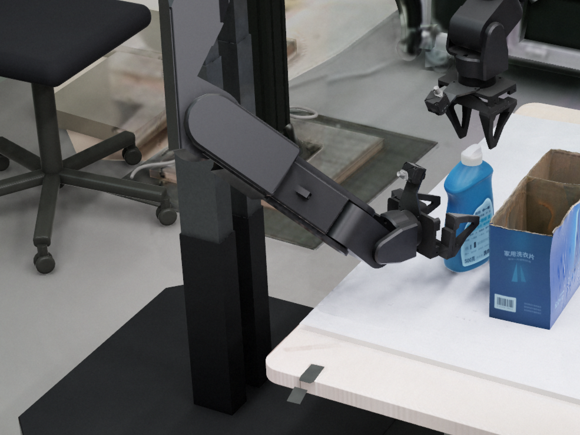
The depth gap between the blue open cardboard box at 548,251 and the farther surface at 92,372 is 0.75 meters.
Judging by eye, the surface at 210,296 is 3.07 meters from the camera.
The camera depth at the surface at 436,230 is 2.64 meters.
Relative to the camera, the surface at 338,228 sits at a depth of 2.57 meters.
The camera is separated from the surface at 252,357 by 3.21 meters.
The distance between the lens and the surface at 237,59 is 2.93 meters.
